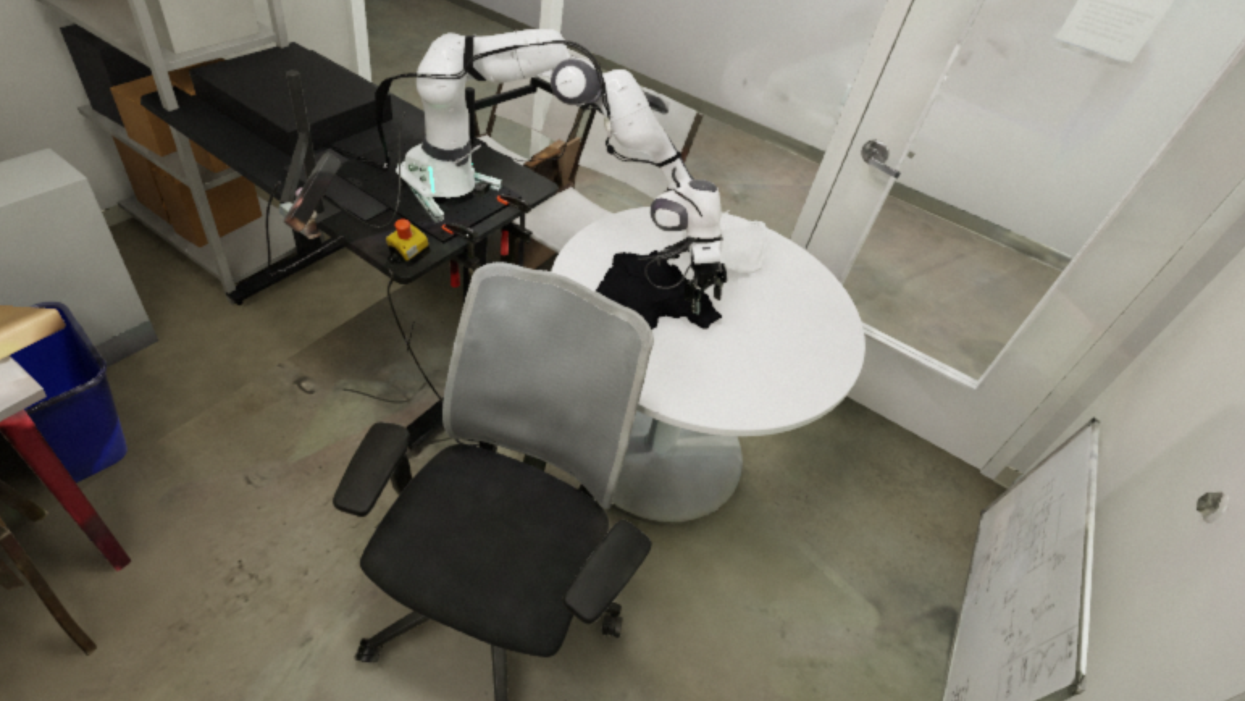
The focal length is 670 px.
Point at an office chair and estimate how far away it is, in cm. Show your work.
Location: (567, 362)
Endpoints: (436, 620), (640, 315)
Size in pixels = √((640 − 436)² + (620 − 315)²) = 367 px
True size ≈ 81.1 cm
Distance = focal length × true size ÷ size in pixels = 670 × 81.1 ÷ 367 = 148.1 cm
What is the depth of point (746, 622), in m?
1.953
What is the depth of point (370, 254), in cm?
167.3
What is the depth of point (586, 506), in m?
1.697
